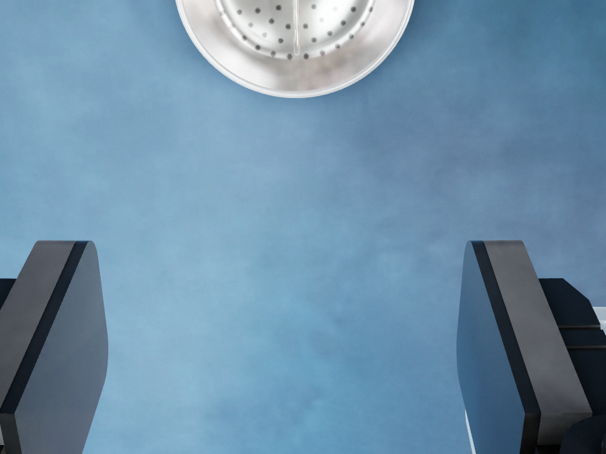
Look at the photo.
<question>For the surface at (x=83, y=430) and the surface at (x=594, y=425), whose distance to the camera is larger? Return JSON.</question>
<answer>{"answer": "surface at (x=83, y=430)"}</answer>
<question>Tell me the distance from the camera to the surface at (x=500, y=395). Give it in mm. Return JSON.</question>
<answer>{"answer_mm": 107}</answer>
<question>From the camera, how far is the surface at (x=190, y=2) in mm? Return JSON.</question>
<answer>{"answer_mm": 190}</answer>
<question>Estimate the camera's range to the surface at (x=492, y=442). Give it in mm. Return JSON.</question>
<answer>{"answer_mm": 112}</answer>
<question>From where the camera stands, is the surface at (x=542, y=416) or the surface at (x=464, y=375) closer? Return JSON.</question>
<answer>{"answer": "surface at (x=542, y=416)"}</answer>
<question>Estimate the distance that separates the surface at (x=190, y=2) and the surface at (x=594, y=425). Give it in mm. Return JSON.</question>
<answer>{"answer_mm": 126}</answer>
<question>How distant is the surface at (x=500, y=395) from the surface at (x=542, y=416) in mm? Return JSON.</question>
<answer>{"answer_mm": 12}</answer>
